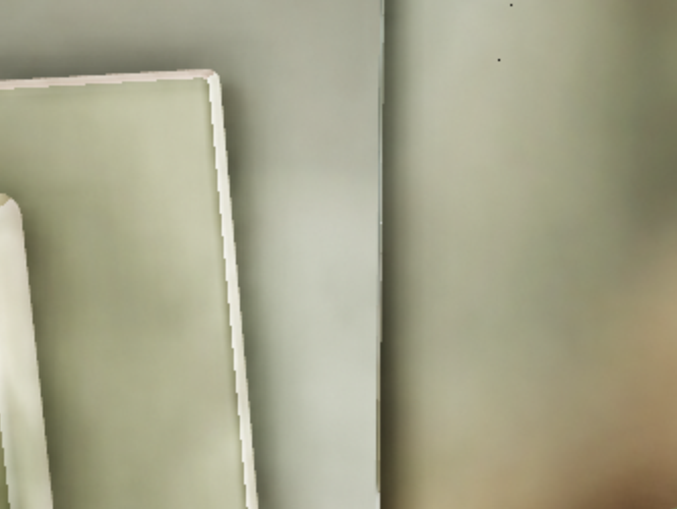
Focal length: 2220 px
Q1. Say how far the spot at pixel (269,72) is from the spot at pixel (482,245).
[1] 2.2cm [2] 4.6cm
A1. [1]

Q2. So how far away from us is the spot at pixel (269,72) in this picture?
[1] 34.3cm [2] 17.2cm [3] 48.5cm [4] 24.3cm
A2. [2]

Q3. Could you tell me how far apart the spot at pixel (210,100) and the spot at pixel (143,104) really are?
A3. 0.5cm

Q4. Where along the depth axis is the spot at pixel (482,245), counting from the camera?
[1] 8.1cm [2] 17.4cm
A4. [2]

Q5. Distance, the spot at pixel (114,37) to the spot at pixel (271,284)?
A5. 2.3cm

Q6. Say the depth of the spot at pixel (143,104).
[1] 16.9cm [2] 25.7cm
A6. [1]

